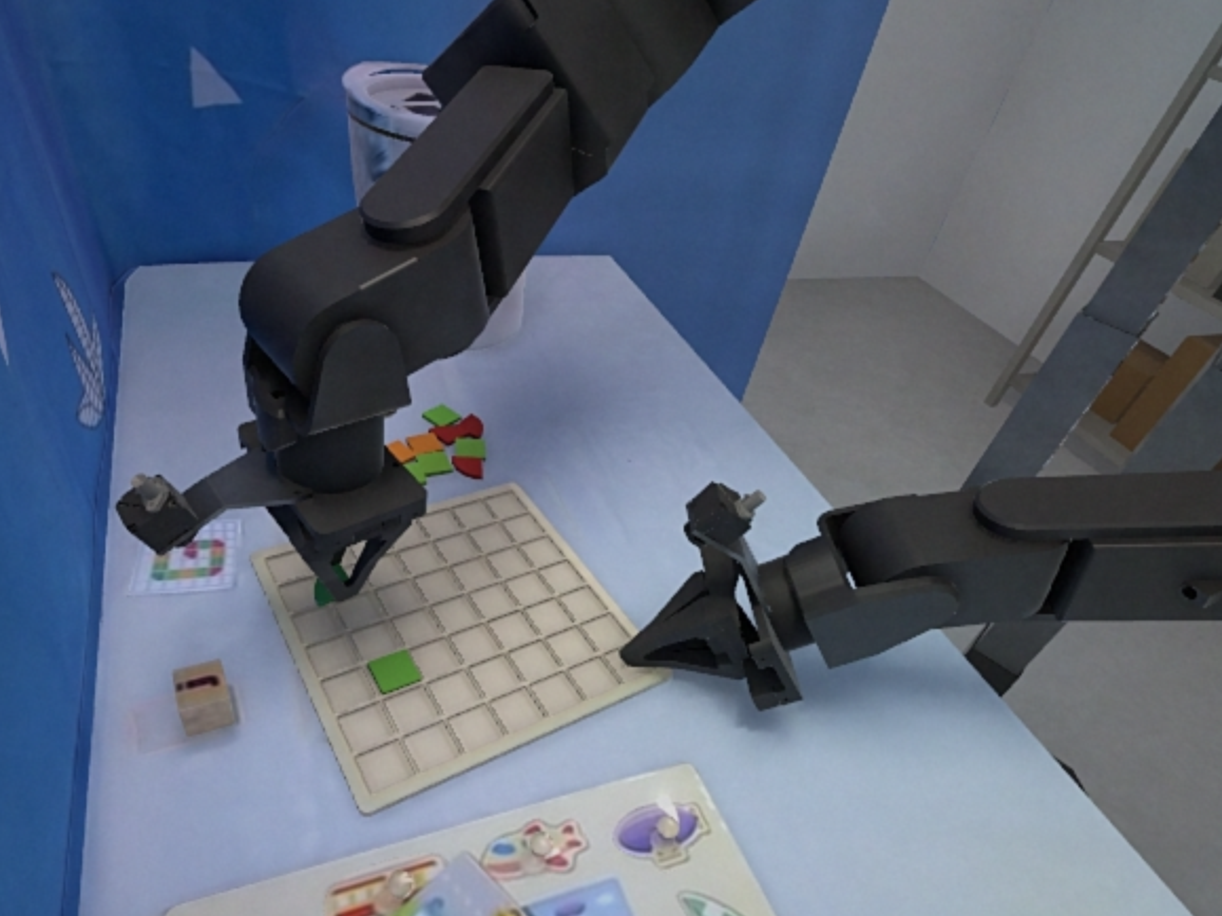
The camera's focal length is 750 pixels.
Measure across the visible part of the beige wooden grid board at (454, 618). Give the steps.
True size ≈ 22.0 cm
Edge pixels: (304, 687), (582, 561)
Size in the image = √((582 − 304)² + (687 − 561)²) = 305 px
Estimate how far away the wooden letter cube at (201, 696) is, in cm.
42.5
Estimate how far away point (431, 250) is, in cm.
33.4
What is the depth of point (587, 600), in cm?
54.8
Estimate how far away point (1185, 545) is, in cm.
38.5
